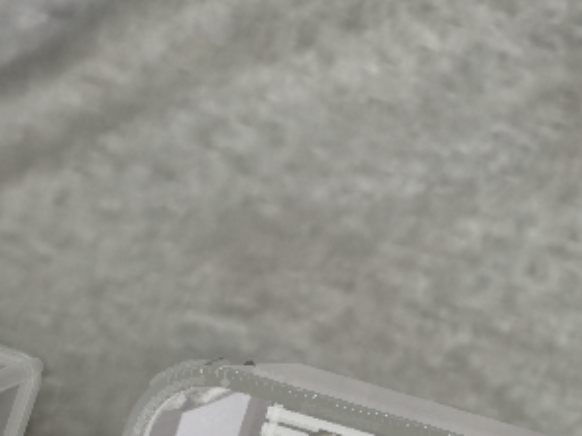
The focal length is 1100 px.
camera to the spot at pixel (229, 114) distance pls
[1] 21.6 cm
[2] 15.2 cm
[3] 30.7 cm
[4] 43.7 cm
[1] 21.6 cm

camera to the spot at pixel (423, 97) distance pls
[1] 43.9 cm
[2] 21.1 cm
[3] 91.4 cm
[2] 21.1 cm

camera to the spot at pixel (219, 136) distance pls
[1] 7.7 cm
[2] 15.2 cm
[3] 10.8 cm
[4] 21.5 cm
[4] 21.5 cm

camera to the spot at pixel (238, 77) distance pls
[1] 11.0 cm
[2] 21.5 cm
[2] 21.5 cm

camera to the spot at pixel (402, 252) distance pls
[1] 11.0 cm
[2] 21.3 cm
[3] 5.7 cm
[2] 21.3 cm

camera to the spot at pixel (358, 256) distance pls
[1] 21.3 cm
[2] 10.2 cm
[1] 21.3 cm

